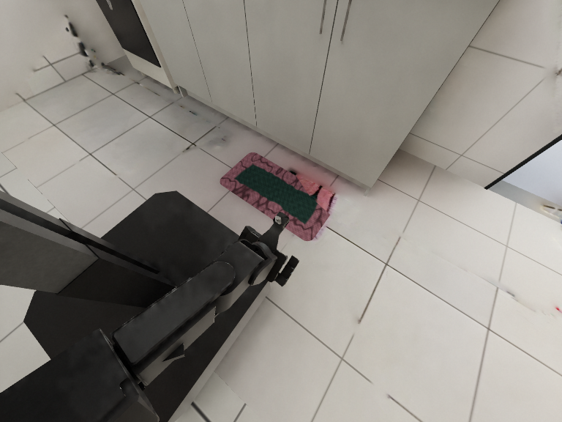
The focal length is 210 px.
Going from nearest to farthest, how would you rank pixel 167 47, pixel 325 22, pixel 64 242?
1. pixel 64 242
2. pixel 325 22
3. pixel 167 47

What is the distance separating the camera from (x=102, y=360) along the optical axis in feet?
0.658

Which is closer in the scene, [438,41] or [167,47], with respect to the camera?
[438,41]

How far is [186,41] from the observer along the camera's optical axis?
111.6 centimetres

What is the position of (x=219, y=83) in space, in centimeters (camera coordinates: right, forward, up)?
(-35.3, 119.6, 73.4)

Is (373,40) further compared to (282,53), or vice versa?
(282,53)

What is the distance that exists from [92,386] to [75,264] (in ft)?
0.864

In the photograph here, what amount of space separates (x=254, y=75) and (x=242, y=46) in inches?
4.71

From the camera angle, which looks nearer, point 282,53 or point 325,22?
point 325,22

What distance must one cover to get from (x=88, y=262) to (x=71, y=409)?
0.279m

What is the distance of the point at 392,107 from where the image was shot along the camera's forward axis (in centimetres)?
73.3

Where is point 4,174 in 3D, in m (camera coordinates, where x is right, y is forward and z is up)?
(-1.608, 1.202, 0.210)

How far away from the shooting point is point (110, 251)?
0.510 m

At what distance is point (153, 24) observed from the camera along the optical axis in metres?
1.178

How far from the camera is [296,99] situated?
0.955 meters

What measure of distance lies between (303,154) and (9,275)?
3.963 feet

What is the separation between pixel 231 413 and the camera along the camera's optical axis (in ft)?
2.362

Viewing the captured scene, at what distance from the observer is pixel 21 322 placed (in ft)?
2.764

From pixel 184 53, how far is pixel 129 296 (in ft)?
4.344

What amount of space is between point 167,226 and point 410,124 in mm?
978

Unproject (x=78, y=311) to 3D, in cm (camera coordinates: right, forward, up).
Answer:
(-64.1, 65.6, -31.6)

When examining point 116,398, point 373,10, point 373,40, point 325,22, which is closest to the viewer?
point 116,398

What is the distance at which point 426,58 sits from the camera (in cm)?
58.9
